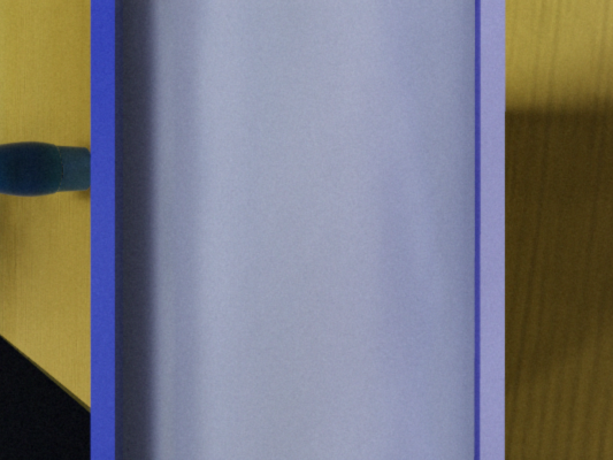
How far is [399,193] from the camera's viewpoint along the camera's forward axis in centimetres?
7.4

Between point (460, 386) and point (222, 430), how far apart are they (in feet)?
0.067

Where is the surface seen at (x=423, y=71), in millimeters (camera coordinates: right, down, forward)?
(10, -13, 74)

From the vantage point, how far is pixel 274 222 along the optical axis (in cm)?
7.4

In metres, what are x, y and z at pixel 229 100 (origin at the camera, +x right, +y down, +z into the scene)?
(-0.007, -0.011, 0.074)

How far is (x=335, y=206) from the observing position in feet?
0.243

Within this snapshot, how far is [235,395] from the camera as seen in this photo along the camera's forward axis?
0.074m

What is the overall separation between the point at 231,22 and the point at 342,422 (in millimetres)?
35

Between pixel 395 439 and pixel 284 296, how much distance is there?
0.015 meters

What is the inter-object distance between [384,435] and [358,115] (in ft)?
0.089

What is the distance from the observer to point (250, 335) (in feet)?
0.243

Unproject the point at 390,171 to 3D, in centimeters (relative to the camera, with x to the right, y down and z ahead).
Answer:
(0.7, -0.5, 7.4)

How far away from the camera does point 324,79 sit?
74 millimetres

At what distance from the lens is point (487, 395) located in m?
0.072

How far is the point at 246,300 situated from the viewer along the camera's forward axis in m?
0.074

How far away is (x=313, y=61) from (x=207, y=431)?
33 mm

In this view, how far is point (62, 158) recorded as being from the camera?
58.2 cm
